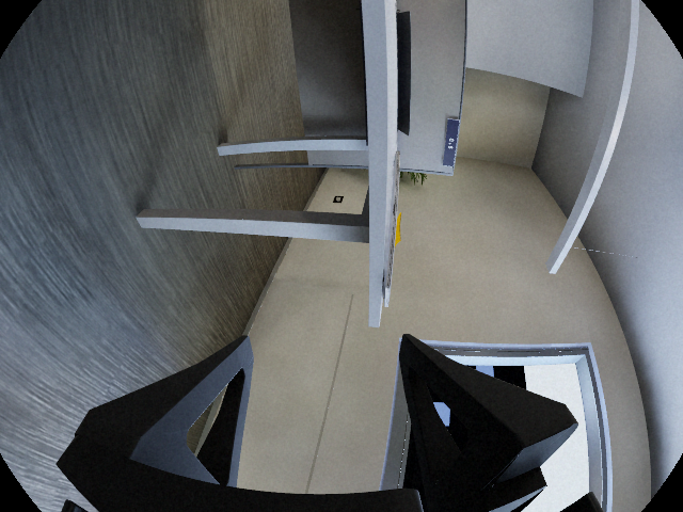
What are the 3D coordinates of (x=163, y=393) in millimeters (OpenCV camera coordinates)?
(-44, 34, 52)

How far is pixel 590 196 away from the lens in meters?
1.003

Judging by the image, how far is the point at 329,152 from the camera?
1.200 metres

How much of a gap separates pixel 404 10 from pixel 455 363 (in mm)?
1147

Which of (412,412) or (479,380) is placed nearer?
(479,380)

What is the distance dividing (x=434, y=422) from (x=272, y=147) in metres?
1.232

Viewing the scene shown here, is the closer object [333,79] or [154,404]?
[154,404]

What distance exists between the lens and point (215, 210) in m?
0.722

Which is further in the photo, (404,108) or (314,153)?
(314,153)

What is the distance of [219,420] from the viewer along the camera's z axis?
0.081 metres

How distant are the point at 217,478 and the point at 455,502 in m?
0.077

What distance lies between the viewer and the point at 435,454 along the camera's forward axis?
0.245 feet

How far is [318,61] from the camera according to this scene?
90.7 centimetres

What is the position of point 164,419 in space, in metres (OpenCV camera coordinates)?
(-0.038, 0.036, 0.043)

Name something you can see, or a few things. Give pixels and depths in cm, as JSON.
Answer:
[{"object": "blue desk sign", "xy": [447, 153], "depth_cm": 106.5}, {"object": "closed silver laptop", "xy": [393, 206], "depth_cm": 53.2}]

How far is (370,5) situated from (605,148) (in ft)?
4.736

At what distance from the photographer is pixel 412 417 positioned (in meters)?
0.092

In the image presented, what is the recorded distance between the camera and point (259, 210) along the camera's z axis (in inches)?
27.40
